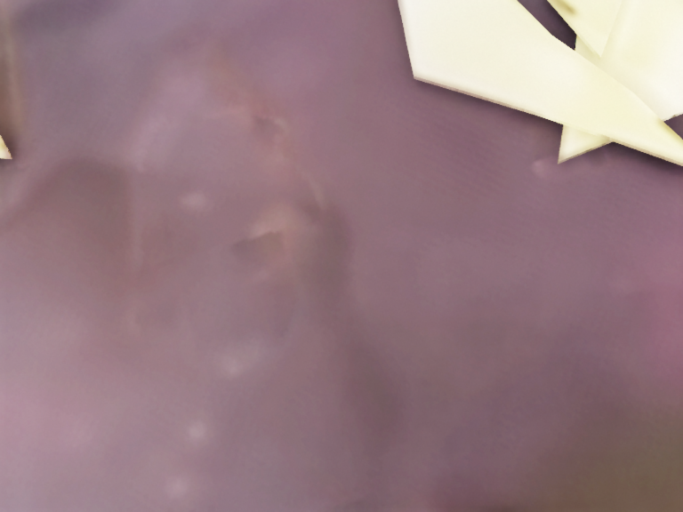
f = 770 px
Farther one, the point at (306, 337) or the point at (453, 56)? Use a full sentence. Looking at the point at (306, 337) and the point at (453, 56), the one further back is the point at (453, 56).
Compute the depth of the pale yellow-green paper cutout at (442, 39) in camera coordinates. Use a full sentence. The pale yellow-green paper cutout at (442, 39) has a depth from the camera of 8.9 in.
Length of the straight line joining the point at (592, 356) and the point at (401, 452)? Use a full sentence. Taking depth into account, the point at (592, 356) and the point at (401, 452) are 2.1 in apart.
